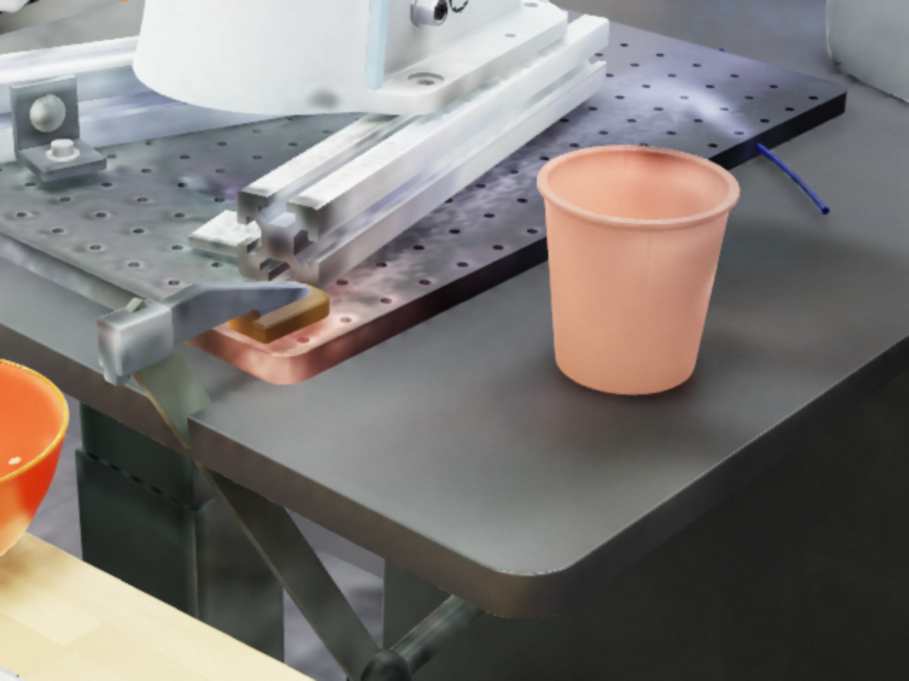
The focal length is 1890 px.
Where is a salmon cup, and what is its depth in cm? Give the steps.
Pixel: (612, 332)
Opposite edges: (638, 146), (638, 394)
Size in the image = 394 - 146 = 248 px
Actual size ≈ 10.3 cm
Depth = focal length × actual size / size in the image = 1890 × 10.3 / 248 = 78.5 cm
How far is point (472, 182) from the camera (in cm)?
91.3
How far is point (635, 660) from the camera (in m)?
1.415
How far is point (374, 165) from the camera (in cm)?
80.2
